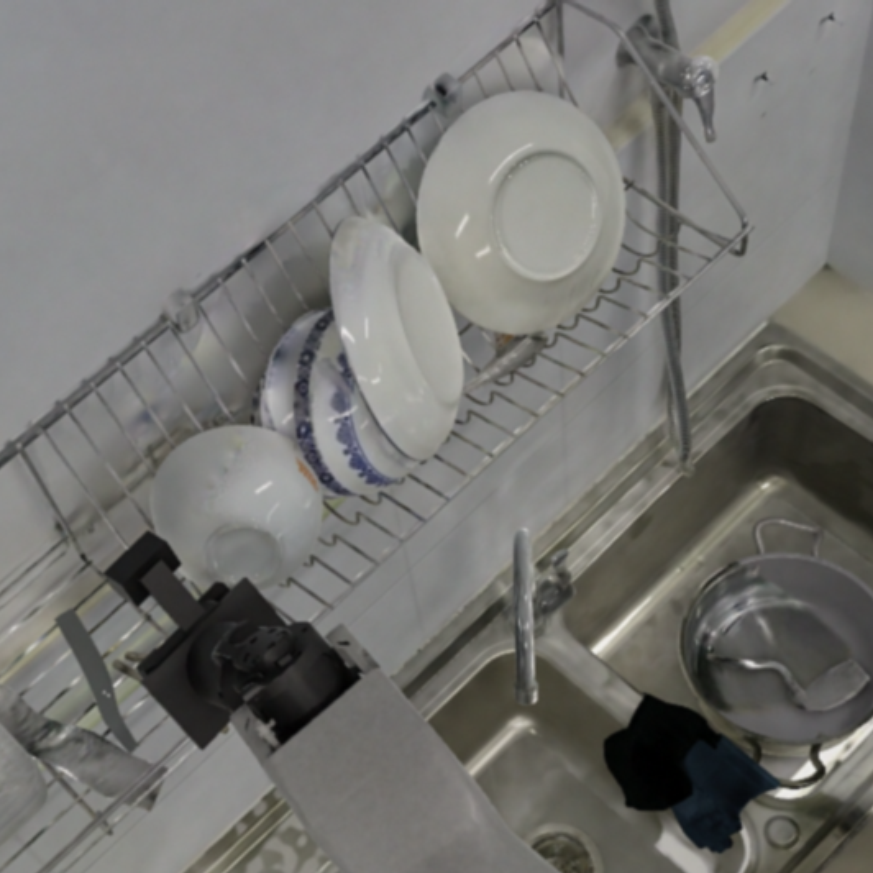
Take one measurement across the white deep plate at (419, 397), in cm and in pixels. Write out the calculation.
True size ≈ 19.3 cm
Edge pixels: (359, 216), (436, 449)
Size in the image = √((436 − 359)² + (449 − 216)²) = 245 px
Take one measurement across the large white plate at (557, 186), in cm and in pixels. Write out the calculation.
True size ≈ 20.4 cm
Edge pixels: (521, 90), (521, 334)
Size in the image = 334 − 90 = 244 px
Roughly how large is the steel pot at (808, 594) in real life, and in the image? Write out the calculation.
True size ≈ 26.4 cm
Edge pixels: (712, 574), (868, 721)
Size in the image = √((868 − 712)² + (721 − 574)²) = 214 px
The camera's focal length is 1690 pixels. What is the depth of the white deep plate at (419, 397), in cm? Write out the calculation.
Depth = focal length × true size / size in the image = 1690 × 19.3 / 245 = 133.1 cm
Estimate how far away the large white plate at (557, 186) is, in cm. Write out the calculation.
Depth = focal length × true size / size in the image = 1690 × 20.4 / 244 = 141.3 cm
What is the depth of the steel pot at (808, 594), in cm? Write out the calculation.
Depth = focal length × true size / size in the image = 1690 × 26.4 / 214 = 208.5 cm
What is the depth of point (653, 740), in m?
1.930
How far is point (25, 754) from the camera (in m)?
1.270
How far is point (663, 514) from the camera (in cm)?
215.7
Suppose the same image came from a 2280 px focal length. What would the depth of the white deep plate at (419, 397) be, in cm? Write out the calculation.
Depth = focal length × true size / size in the image = 2280 × 19.3 / 245 = 179.6 cm
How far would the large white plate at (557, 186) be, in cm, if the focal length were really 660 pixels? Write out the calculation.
Depth = focal length × true size / size in the image = 660 × 20.4 / 244 = 55.2 cm
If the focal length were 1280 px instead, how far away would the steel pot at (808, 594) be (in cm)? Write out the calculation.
Depth = focal length × true size / size in the image = 1280 × 26.4 / 214 = 157.9 cm
